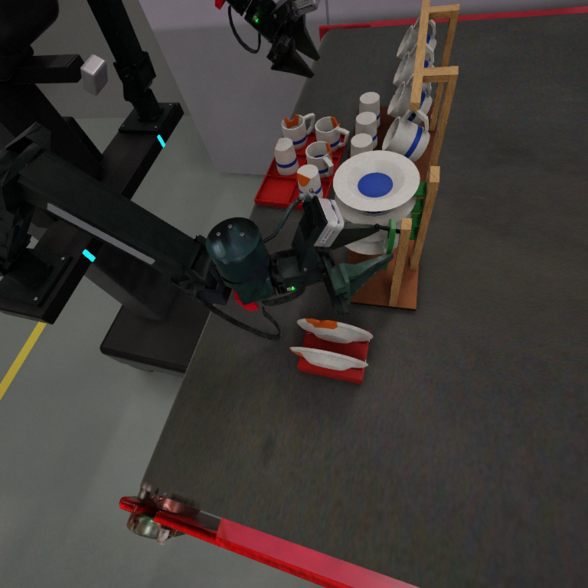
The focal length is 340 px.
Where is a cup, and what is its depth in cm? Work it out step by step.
Position in the image: (331, 135)
Edge pixels: (317, 121), (343, 146)
Span in the image = √((343 − 317)² + (146 − 121)²) = 36 px
Actual span ≈ 8.3 cm
Distance = focal length × actual span / span in the image = 340 × 8.3 / 36 = 78.4 cm
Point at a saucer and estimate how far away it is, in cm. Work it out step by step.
Position in the image: (329, 362)
Edge pixels: (292, 351), (362, 367)
Span in the image = √((362 − 292)² + (367 − 351)²) = 72 px
Actual span ≈ 10.6 cm
Distance = focal length × actual span / span in the image = 340 × 10.6 / 72 = 50.1 cm
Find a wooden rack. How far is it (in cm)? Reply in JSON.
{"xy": [423, 161], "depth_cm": 74.6}
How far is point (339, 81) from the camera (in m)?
0.958
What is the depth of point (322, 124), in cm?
80.2
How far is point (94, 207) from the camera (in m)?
0.386
